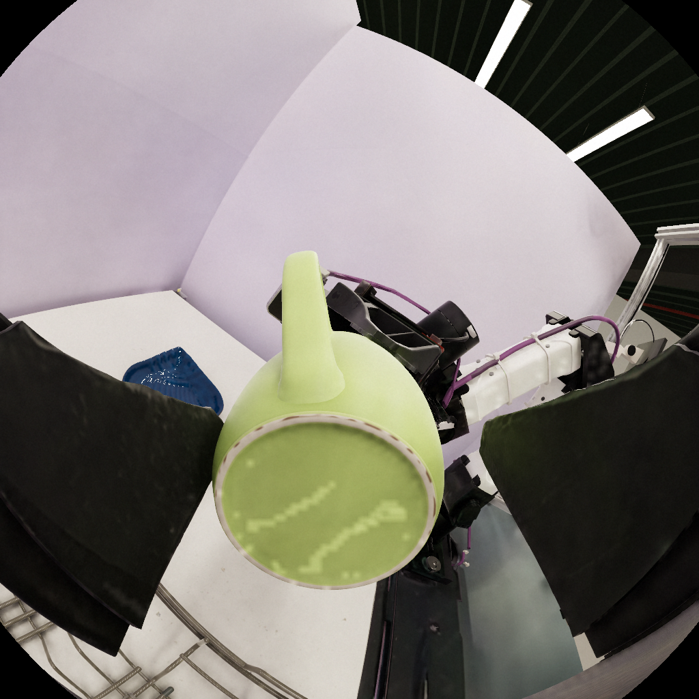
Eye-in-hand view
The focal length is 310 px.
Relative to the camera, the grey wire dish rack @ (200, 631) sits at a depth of 131mm.
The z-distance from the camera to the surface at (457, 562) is 451mm.
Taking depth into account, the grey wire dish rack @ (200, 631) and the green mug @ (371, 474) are 213mm apart.
